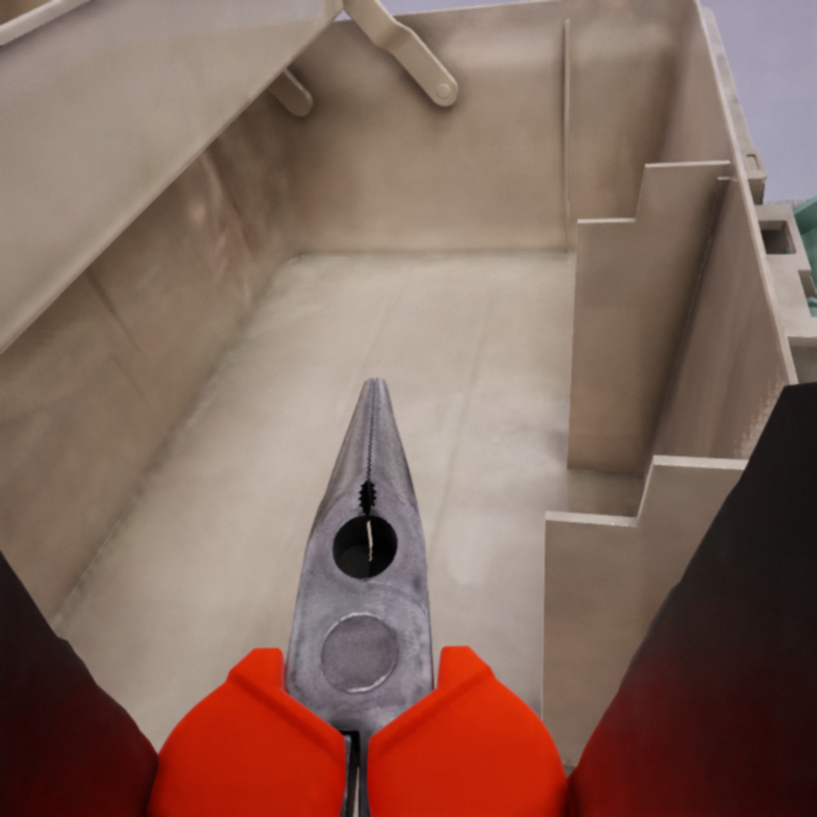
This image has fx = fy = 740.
Measured only along the gripper's pointing direction, how far away from the fingertips is the orange pliers? Answer: Roughly 11 millimeters.
from the fingertips, is the spot at column 596, row 127 under 640 millimeters away Answer: Yes.
How should the TCP move, along its own three axes, to reach the spot at column 787, row 201? Answer: Right 197 millimeters / up 145 millimeters / forward 292 millimeters.
Figure out if the end effector must move up or down in its own image frame to point at the spot at column 386, row 596. Answer: Up.
In the left-right direction, how far is the orange pliers from the fingers? Answer: Left 1 millimeter.
Given the gripper's current pointing direction, how far ahead of the fingertips is the spot at column 386, row 596? Answer: Roughly 16 millimeters.
